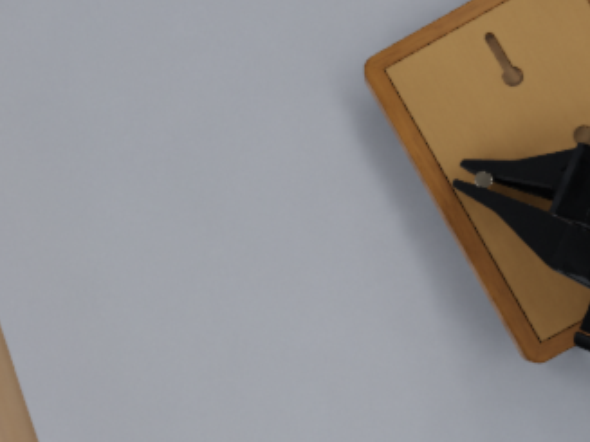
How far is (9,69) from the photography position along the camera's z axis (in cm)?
55.1

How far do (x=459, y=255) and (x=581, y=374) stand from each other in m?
0.089

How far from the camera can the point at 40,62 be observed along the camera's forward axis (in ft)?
1.797

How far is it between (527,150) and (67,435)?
302 millimetres

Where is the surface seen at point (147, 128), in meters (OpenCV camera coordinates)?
(-0.085, -0.052, 0.534)

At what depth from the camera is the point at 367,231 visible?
19.97 inches

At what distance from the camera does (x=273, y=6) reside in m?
0.525

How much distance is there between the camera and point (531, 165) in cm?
38.8

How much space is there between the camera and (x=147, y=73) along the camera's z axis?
536 millimetres

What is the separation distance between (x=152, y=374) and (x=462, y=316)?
0.178 metres

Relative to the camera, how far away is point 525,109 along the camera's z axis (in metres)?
0.452

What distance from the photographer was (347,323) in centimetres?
50.6

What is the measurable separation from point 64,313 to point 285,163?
156 millimetres

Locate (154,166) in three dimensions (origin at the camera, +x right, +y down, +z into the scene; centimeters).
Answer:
(-8.0, -3.1, 53.1)

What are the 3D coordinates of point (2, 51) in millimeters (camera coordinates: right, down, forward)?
(-172, -100, 553)

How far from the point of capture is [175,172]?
0.529 meters
